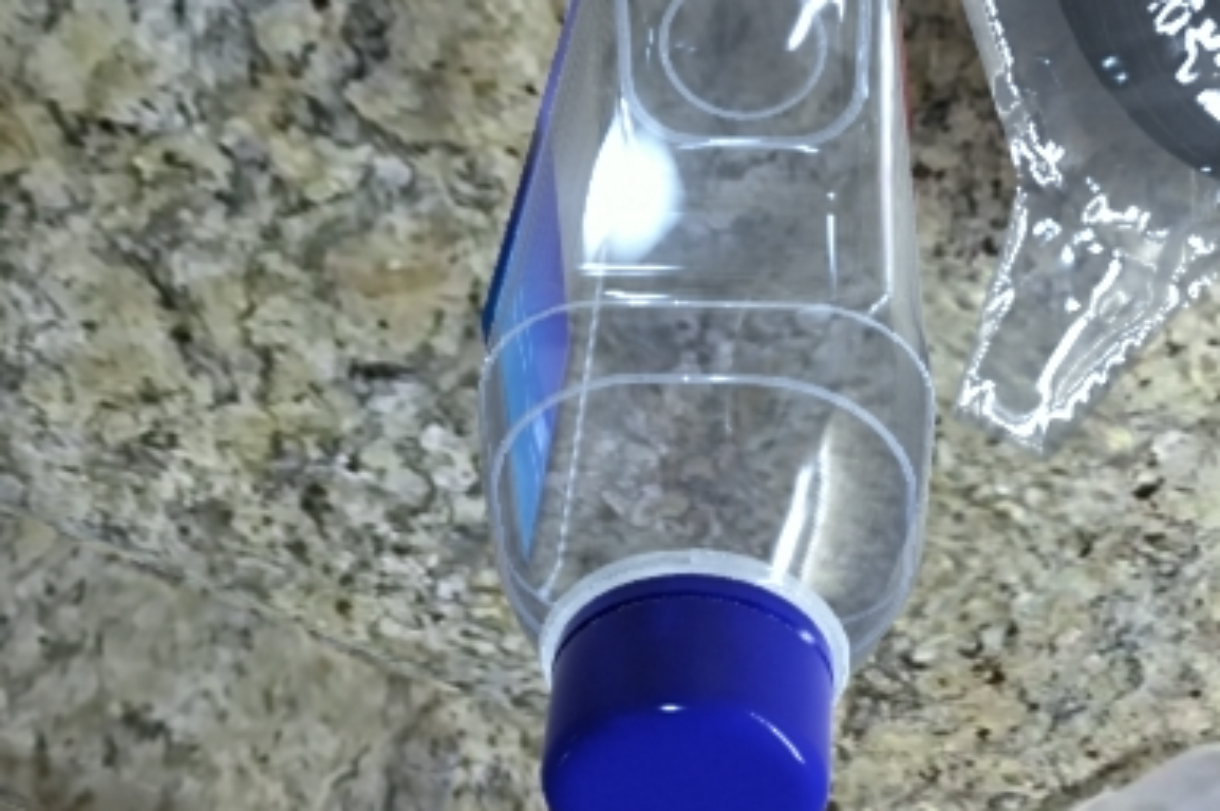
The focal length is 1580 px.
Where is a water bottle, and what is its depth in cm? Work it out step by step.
Pixel: (746, 258)
Endpoints: (488, 298), (922, 311)
Apparent span = √((922 − 488)² + (311 − 298)²) = 434 px
Actual span ≈ 5.5 cm
Distance = focal length × actual span / apparent span = 1580 × 5.5 / 434 = 20.0 cm
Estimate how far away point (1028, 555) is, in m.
0.397
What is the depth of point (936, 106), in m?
0.321
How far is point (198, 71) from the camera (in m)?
0.317
